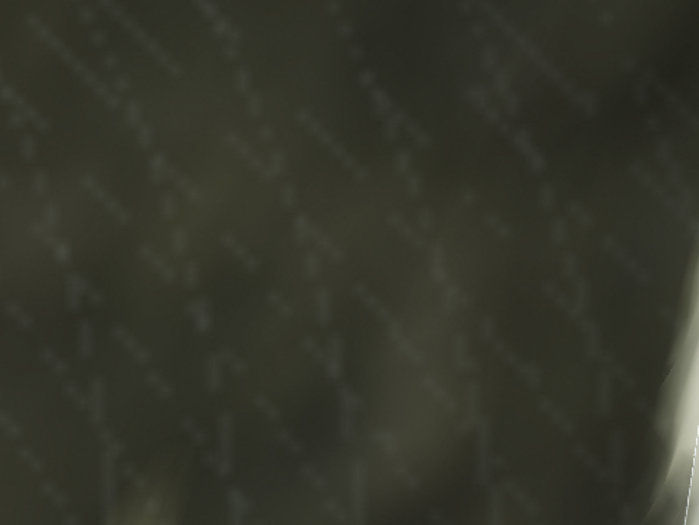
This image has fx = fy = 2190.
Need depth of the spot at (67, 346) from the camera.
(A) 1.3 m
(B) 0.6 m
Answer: (A) 1.3 m
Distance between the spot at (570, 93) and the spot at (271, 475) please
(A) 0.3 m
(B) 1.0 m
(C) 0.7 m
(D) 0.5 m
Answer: (A) 0.3 m
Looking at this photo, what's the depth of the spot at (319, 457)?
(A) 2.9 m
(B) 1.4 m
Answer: (B) 1.4 m
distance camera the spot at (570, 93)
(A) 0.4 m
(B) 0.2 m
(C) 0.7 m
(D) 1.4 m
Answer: (D) 1.4 m
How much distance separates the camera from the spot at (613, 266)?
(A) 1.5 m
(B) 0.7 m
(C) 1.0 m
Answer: (A) 1.5 m
